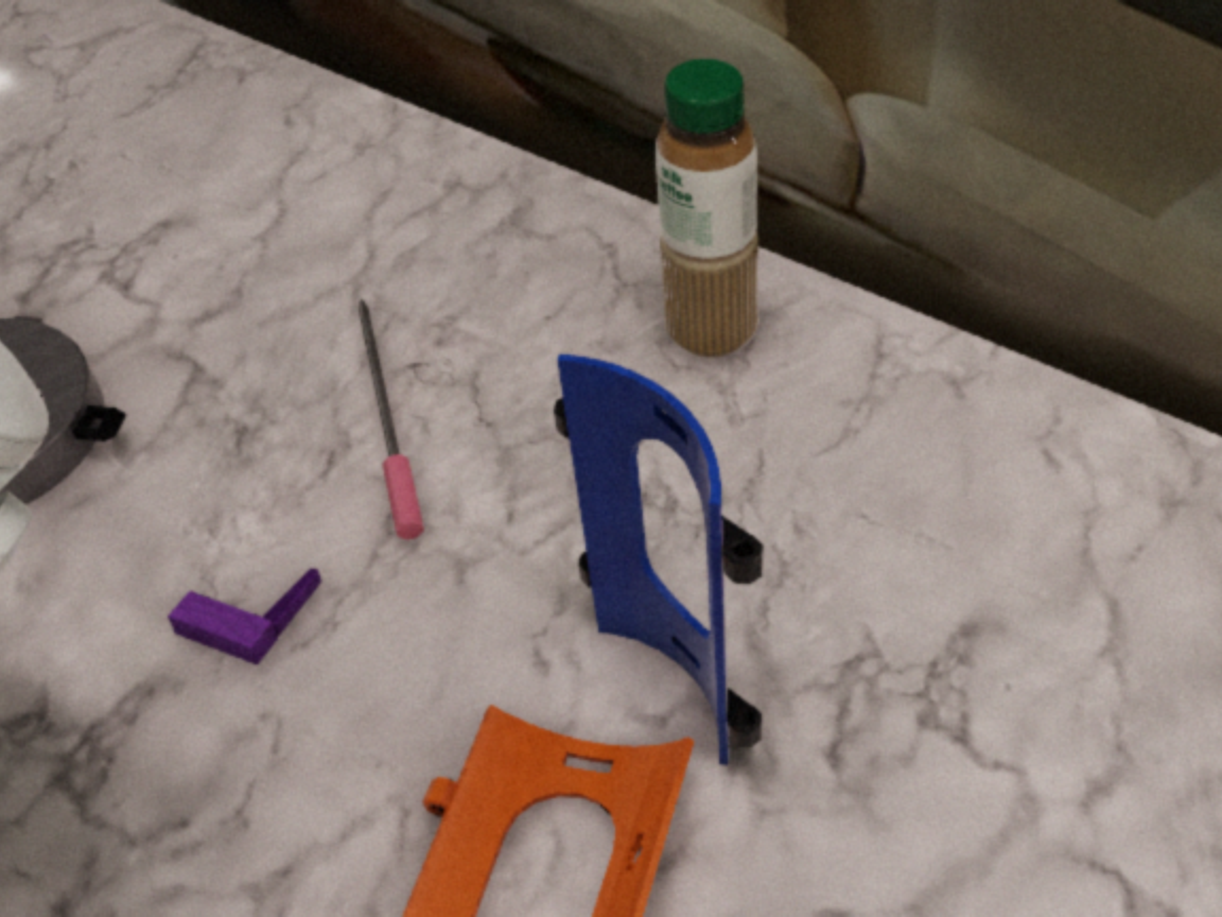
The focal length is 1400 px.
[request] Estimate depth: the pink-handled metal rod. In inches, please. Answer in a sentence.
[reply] The pink-handled metal rod sits about 28.8 inches away.
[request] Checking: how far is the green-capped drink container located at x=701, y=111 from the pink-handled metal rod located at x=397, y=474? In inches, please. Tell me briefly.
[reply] Straight line: 9.6 inches.
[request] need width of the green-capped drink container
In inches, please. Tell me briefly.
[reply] Maybe 2.0 inches.
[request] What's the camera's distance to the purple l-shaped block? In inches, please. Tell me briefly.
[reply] Maybe 26.0 inches.
